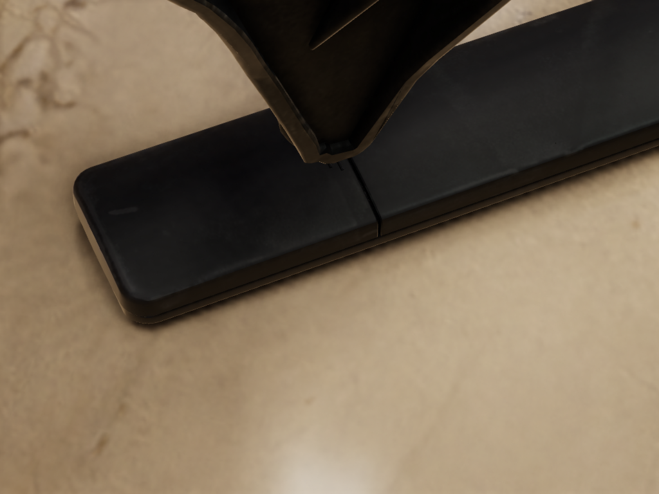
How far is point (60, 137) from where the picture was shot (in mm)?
495

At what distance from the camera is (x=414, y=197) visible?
47.1cm

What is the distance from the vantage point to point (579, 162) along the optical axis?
1.584ft

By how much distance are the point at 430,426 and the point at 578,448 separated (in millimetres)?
30

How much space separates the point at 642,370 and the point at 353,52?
0.351ft

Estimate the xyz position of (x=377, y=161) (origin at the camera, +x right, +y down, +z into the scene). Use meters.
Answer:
(0.010, -0.018, 0.474)

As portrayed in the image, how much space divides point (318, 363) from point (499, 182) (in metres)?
0.06

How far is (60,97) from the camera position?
50.2 centimetres

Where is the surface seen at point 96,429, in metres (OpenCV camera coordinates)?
(-0.047, 0.037, 0.451)

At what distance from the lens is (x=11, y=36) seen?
1.681 ft

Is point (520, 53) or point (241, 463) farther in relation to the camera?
point (520, 53)

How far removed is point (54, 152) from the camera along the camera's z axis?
49.3 centimetres

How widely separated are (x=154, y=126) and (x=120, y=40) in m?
0.03

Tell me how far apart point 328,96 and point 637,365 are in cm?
10.1

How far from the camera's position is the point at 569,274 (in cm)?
47.5

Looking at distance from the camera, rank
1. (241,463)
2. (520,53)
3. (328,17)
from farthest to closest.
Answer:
(520,53) > (241,463) > (328,17)

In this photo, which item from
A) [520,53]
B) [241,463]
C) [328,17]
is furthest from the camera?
[520,53]

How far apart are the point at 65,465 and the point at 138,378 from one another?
25 mm

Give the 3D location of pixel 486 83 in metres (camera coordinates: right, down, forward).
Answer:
(0.034, -0.036, 0.487)

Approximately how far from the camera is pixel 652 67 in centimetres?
49.0

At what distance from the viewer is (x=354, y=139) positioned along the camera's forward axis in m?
0.42

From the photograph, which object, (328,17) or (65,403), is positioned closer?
(328,17)

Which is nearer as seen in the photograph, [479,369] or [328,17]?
[328,17]
